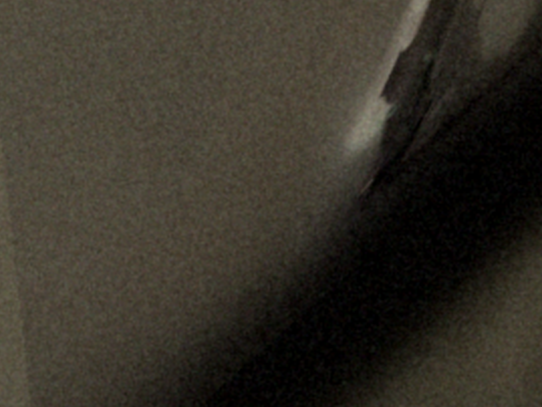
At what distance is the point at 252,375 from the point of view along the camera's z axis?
3.083 metres

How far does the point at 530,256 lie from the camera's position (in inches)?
135.94

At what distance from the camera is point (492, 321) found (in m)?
3.455

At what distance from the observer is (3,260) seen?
2.644m

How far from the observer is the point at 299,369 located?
315.3 cm

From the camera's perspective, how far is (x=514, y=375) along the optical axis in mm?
3571

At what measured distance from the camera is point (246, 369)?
10.064 ft

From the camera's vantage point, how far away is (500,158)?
3279 millimetres

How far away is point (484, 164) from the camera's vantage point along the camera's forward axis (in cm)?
325.7
